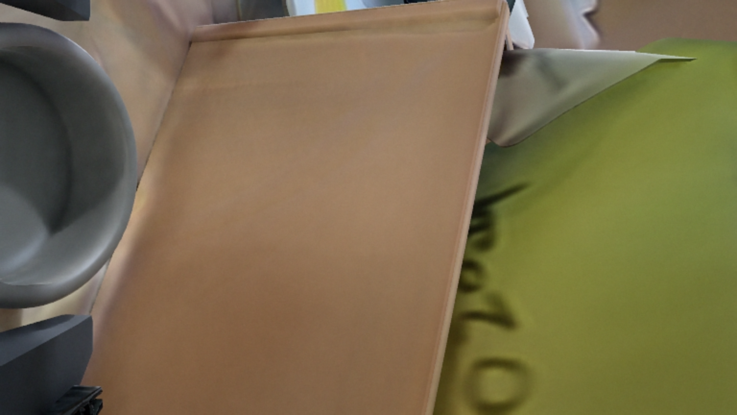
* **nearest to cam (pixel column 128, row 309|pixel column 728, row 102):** pixel column 728, row 102
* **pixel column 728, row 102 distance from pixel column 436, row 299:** 8.9 cm
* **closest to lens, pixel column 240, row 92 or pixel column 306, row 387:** pixel column 306, row 387
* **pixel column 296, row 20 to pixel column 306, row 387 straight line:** 12.4 cm
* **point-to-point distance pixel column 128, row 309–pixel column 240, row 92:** 7.8 cm
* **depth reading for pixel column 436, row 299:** 18.1 cm
